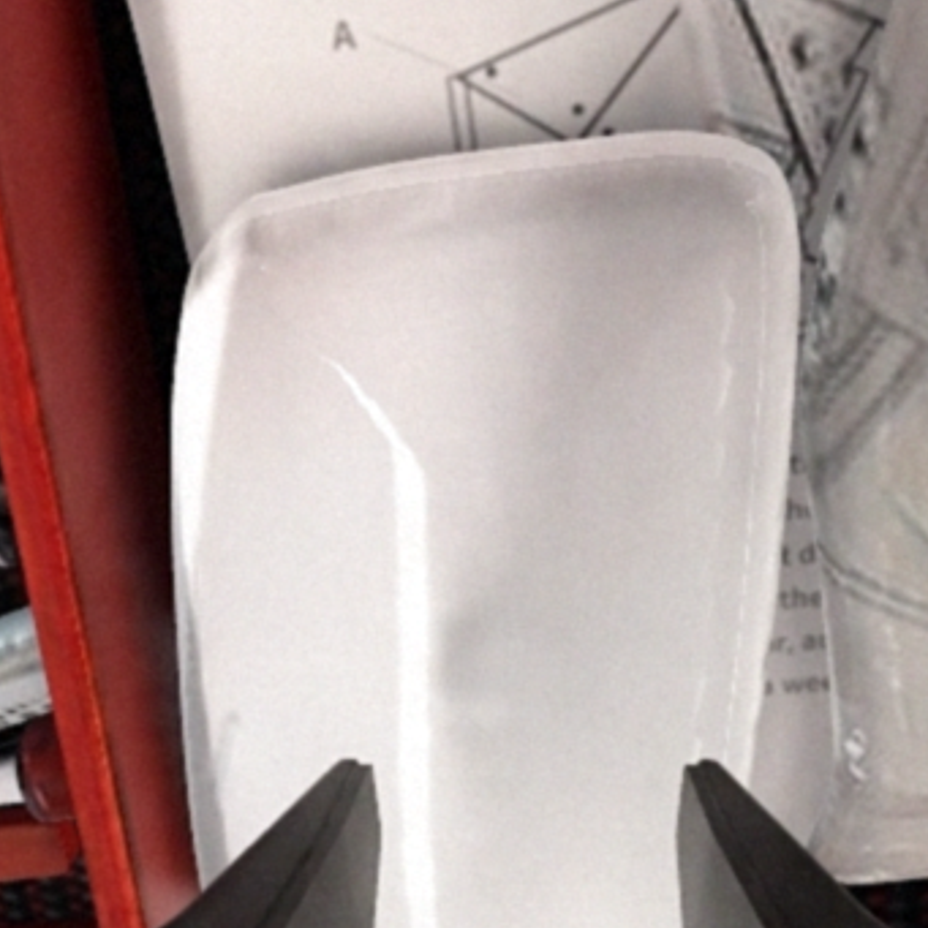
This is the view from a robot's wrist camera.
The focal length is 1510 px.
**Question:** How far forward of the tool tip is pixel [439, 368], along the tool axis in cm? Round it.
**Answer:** 3

